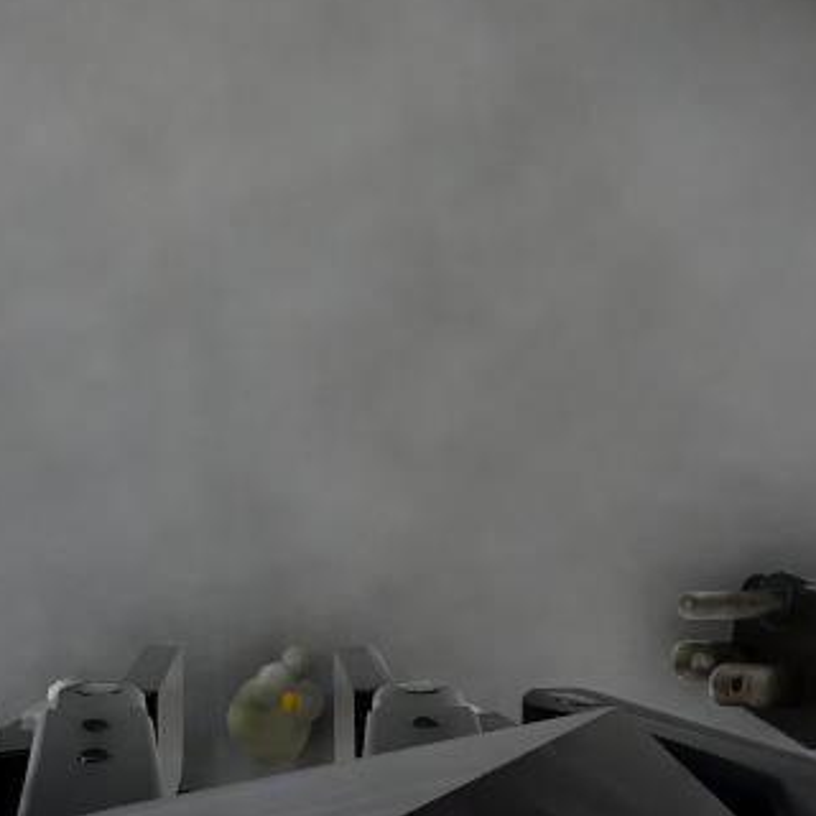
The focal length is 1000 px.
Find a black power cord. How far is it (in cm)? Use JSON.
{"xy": [814, 654], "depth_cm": 16.5}
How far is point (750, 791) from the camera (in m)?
0.096
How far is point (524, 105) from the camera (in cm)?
17.6
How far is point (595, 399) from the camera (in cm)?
18.3
